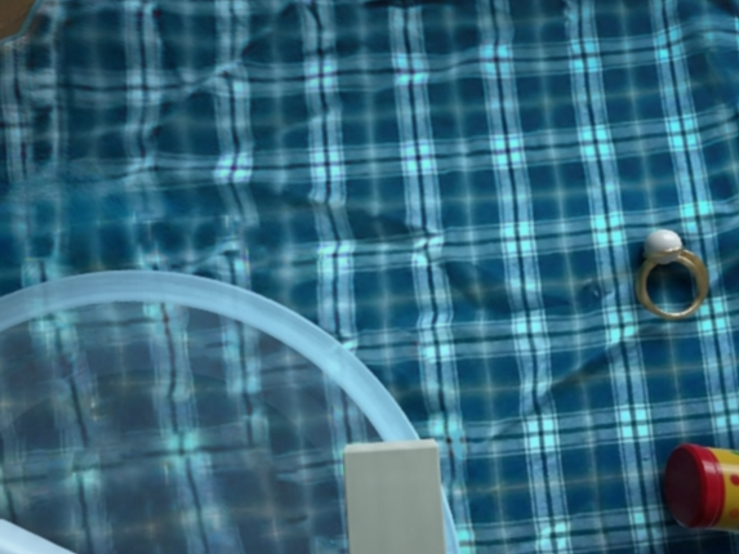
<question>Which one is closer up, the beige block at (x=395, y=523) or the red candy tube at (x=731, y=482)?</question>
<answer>beige block</answer>
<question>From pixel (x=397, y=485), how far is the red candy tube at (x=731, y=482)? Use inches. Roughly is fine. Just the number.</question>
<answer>5</answer>
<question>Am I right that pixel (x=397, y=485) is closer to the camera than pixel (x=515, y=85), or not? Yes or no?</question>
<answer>yes</answer>
